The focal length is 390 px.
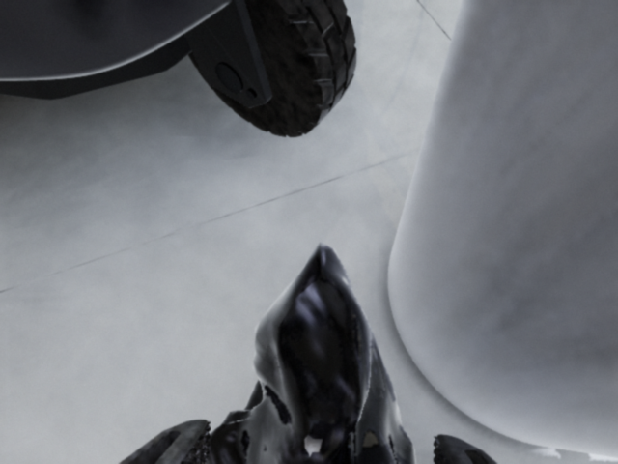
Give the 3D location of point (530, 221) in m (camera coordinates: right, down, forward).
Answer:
(0.052, -0.002, 0.093)

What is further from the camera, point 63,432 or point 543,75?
point 63,432

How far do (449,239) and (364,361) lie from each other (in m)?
0.07

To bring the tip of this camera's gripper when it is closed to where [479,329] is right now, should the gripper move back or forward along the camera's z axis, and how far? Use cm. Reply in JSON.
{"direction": "forward", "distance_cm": 5.4}

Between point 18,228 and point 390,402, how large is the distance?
32.2 centimetres

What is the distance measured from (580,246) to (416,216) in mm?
93

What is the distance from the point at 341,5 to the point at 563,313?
0.23 metres

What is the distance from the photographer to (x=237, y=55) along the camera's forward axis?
0.846ft

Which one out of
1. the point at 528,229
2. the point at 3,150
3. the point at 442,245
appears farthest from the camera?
the point at 3,150

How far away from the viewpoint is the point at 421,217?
0.542 feet

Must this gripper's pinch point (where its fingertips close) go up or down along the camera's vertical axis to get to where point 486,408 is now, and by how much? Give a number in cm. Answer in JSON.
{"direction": "down", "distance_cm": 3.9}

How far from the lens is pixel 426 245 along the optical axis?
0.538 ft

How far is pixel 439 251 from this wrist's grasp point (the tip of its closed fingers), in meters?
0.09

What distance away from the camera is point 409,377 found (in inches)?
9.96

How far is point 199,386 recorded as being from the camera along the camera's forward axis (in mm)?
253

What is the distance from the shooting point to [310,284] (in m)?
0.08

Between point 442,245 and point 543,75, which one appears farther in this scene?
point 442,245

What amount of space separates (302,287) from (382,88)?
33.0 cm

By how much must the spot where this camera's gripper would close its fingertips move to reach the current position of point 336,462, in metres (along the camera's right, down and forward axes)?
(0.004, 0.010, 0.011)

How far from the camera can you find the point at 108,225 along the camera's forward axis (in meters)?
0.31

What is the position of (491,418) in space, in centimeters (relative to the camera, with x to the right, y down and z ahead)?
(9.5, 9.7, 20.5)

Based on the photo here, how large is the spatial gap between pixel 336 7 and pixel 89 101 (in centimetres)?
25.6

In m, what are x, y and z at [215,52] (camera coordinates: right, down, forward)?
(-0.064, -0.123, 0.270)

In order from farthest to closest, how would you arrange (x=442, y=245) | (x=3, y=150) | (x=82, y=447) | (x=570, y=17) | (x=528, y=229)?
(x=3, y=150)
(x=82, y=447)
(x=442, y=245)
(x=528, y=229)
(x=570, y=17)

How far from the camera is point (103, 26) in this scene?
0.14m

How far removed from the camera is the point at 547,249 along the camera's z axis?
92 mm

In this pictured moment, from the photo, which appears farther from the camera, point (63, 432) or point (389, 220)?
point (389, 220)
